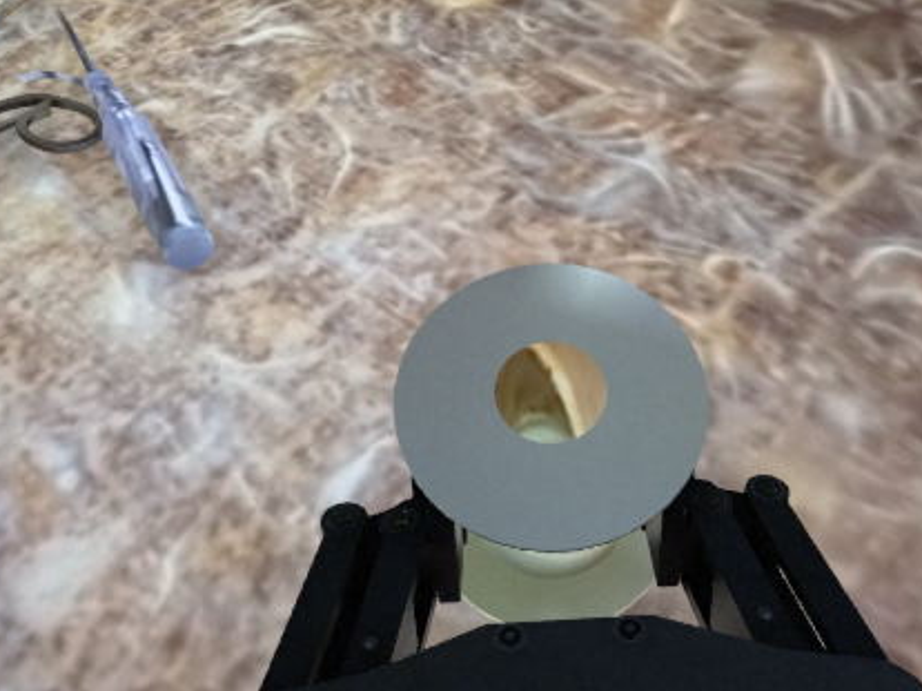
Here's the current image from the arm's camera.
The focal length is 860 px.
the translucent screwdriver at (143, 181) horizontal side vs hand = left
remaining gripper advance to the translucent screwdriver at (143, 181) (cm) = 9
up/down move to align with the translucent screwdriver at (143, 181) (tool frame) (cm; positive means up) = 2
